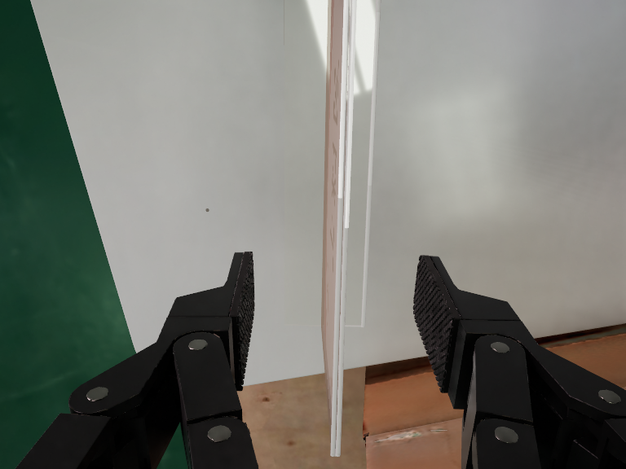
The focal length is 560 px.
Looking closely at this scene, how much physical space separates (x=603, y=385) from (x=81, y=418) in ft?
0.32

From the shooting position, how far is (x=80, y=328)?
51.97 inches

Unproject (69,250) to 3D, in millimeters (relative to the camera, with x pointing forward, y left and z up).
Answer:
(1283, 561, -37)

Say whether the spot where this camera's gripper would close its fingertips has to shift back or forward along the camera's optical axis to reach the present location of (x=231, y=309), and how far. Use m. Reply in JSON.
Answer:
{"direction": "back", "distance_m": 0.039}

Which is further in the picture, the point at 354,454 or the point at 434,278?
the point at 354,454

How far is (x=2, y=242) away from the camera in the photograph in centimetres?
129.7

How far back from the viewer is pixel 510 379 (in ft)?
0.35

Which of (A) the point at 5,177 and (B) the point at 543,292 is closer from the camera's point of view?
(B) the point at 543,292

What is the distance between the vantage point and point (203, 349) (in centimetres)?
11.4

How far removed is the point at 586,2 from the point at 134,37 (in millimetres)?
355

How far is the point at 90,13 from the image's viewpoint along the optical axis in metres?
0.46

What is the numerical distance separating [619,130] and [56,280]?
1.22 meters

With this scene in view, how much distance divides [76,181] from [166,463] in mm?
716

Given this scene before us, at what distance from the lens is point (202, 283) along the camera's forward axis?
19.49 inches

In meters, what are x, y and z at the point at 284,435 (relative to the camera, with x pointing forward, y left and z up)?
(1.131, 0.059, -0.409)

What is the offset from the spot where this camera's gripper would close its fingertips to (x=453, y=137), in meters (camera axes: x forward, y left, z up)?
(0.279, -0.106, 0.091)

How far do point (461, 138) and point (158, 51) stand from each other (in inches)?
10.15

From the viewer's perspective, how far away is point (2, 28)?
1.20 m

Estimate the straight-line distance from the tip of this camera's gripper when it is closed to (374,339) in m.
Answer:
0.33

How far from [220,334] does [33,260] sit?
133.6 cm

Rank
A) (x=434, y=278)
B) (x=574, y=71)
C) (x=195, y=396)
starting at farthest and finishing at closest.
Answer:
(x=574, y=71)
(x=434, y=278)
(x=195, y=396)

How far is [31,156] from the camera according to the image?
1.25m

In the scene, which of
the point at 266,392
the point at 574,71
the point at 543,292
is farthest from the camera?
the point at 266,392

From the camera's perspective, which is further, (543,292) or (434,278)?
(543,292)

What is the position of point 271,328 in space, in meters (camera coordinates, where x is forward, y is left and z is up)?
(0.497, 0.037, -0.084)

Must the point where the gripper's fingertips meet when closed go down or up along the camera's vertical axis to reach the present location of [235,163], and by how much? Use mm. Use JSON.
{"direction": "up", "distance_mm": 73}

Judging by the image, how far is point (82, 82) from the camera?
470mm
